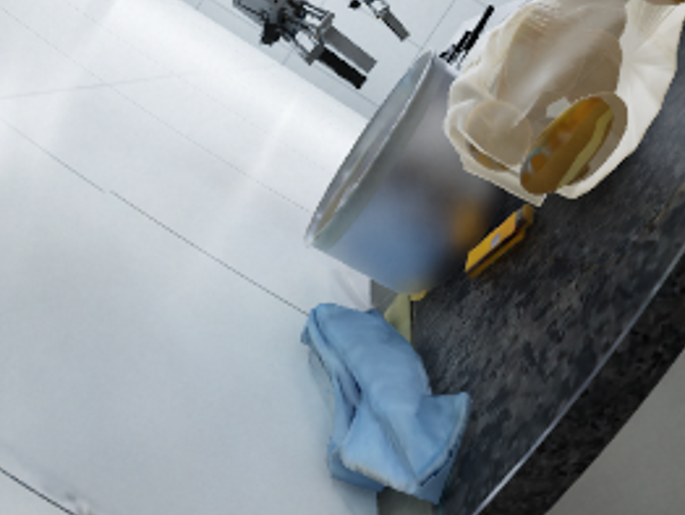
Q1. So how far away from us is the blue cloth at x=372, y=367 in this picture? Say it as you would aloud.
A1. Four hundred ninety-four millimetres.

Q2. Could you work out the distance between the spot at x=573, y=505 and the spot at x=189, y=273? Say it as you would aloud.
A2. Four hundred thirty millimetres.

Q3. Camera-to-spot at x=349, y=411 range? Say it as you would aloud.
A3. Four hundred eighty-seven millimetres.

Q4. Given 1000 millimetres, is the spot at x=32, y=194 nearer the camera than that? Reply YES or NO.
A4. YES.

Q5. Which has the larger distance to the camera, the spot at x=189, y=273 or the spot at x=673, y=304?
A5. The spot at x=189, y=273.

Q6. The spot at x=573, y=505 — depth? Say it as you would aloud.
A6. Four hundred thirty-four millimetres.

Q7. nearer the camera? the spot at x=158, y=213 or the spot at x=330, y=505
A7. The spot at x=330, y=505.

